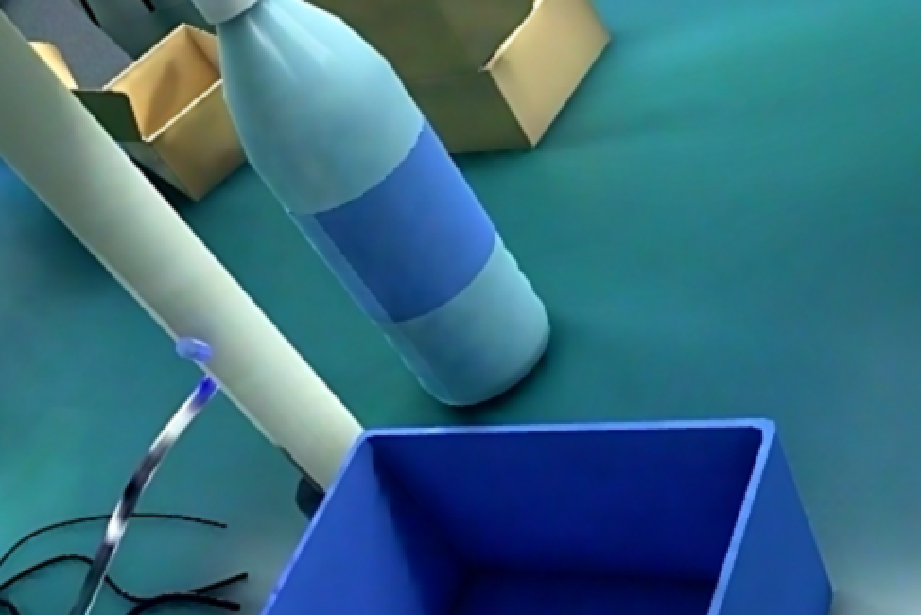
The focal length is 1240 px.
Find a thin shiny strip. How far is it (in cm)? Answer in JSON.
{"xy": [82, 602], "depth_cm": 54.8}
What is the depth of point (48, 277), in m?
0.92
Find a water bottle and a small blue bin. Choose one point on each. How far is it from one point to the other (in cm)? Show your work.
Water bottle: pixel (458, 339), depth ~ 54.0 cm
Small blue bin: pixel (475, 604), depth ~ 48.3 cm
Gap across the image ~ 10.6 cm
Depth gap = 54.0 - 48.3 = 5.7 cm
Total distance = sqrt(gap across the image**2 + depth gap**2) = sqrt(10.6**2 + 5.7**2) = 12.0 cm
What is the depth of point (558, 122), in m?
0.71
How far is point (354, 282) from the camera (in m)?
0.53
